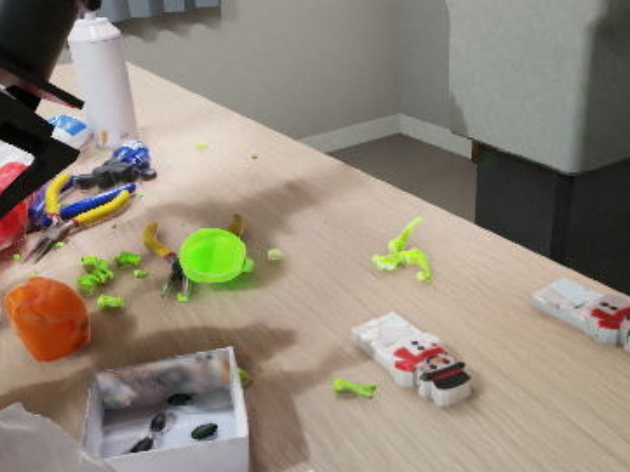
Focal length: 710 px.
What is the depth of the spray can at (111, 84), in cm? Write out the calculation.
Real size ≈ 5.2 cm
Endpoints: (80, 91), (129, 81)
Apparent size = sqrt((129 - 80)^2 + (91 - 81)^2) = 50 px
Distance = focal length * real size / apparent size = 710 * 5.2 / 50 = 73.8 cm
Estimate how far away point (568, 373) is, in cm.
37.4
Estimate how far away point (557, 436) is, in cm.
33.4
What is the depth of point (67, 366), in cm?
41.3
